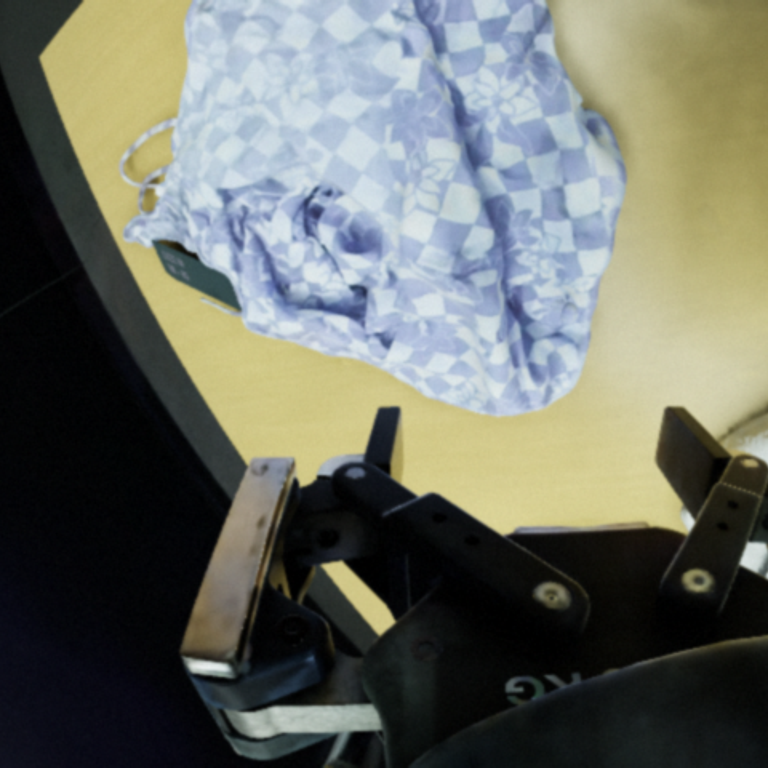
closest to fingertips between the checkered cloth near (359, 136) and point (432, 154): point (432, 154)
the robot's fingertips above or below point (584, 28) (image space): below
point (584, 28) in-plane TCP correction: right by 38 mm, up by 162 mm
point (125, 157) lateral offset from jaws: left by 272 mm
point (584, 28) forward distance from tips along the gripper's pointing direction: 91 mm
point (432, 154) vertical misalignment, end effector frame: up by 90 mm
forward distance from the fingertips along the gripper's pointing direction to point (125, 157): 187 mm
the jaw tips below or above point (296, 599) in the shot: above
